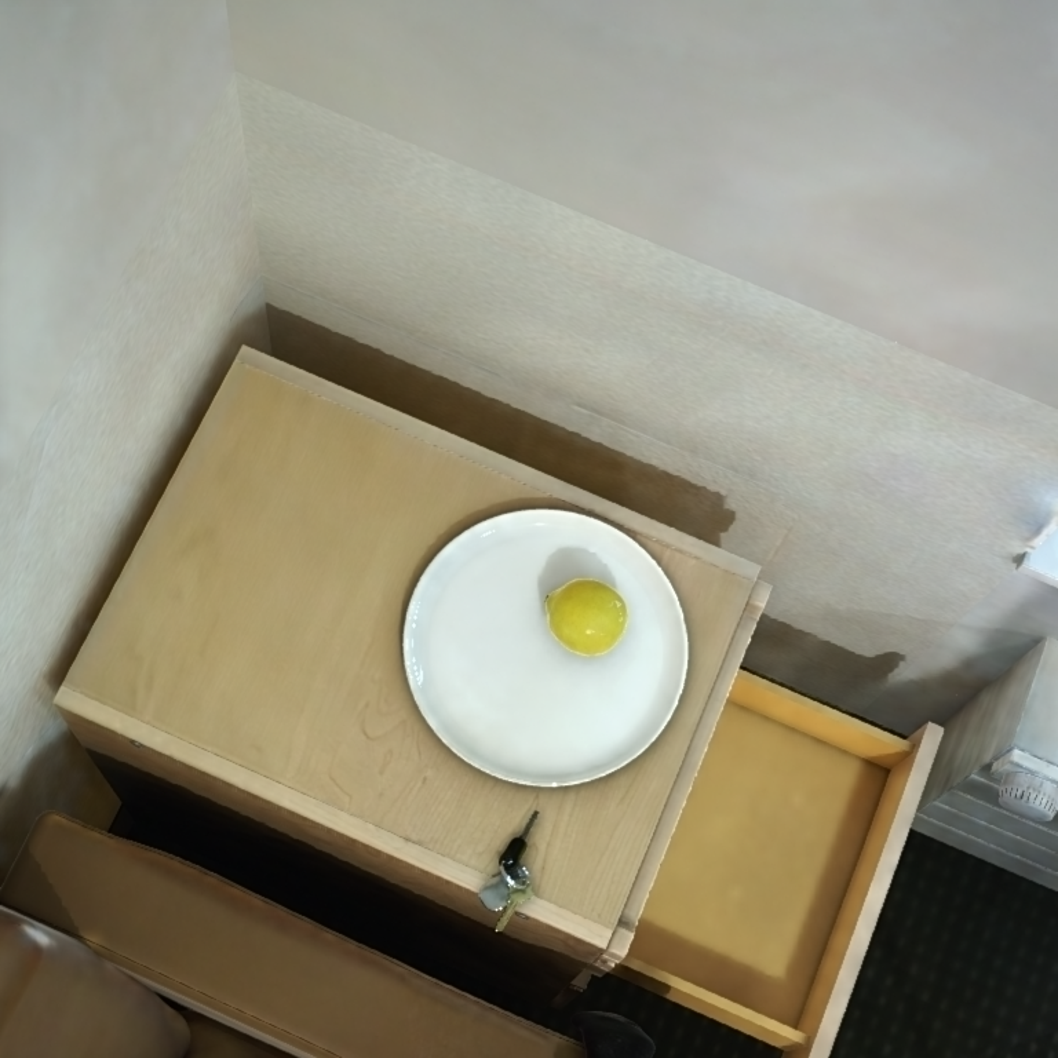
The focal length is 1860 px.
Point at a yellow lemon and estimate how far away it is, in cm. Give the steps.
Pixel: (598, 616)
Endpoints: (570, 581), (606, 652)
Size in pixels = √((606 - 570)² + (652 - 581)²) = 80 px
Real size ≈ 7.3 cm
Distance from the camera = focal length · real size / size in pixels = 1860 · 7.3 / 80 = 169.7 cm
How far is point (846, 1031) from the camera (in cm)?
236.5
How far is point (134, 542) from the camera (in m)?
1.84
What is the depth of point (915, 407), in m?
1.59
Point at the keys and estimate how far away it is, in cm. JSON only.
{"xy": [509, 885], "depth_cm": 165.6}
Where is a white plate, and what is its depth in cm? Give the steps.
Pixel: (524, 703)
Endpoints: (403, 648), (687, 648)
Size in pixels = 687 - 403 = 284 px
Real size ≈ 26.5 cm
Distance from the camera = focal length · real size / size in pixels = 1860 · 26.5 / 284 = 173.6 cm
